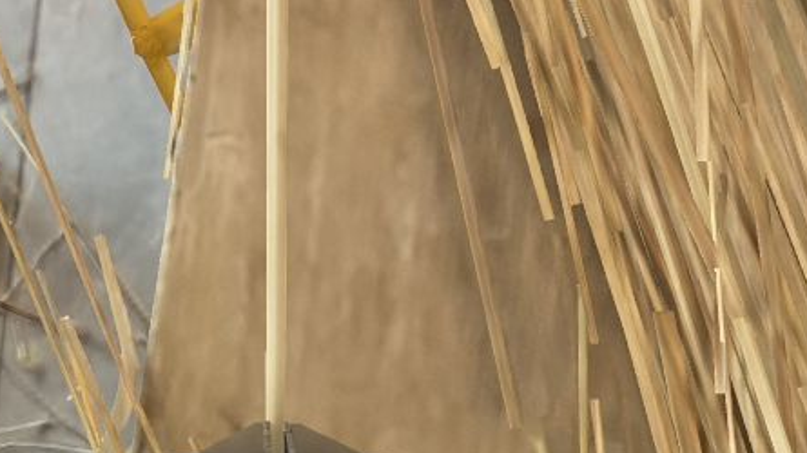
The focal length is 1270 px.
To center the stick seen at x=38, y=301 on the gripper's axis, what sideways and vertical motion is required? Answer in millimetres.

The in-plane displacement from the gripper axis to the stick seen at x=38, y=301 amounts to 55 mm to the left and 11 mm down.

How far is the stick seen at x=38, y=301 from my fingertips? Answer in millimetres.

From the fingertips, the distance to the stick seen at x=38, y=301 comes to 150 mm.

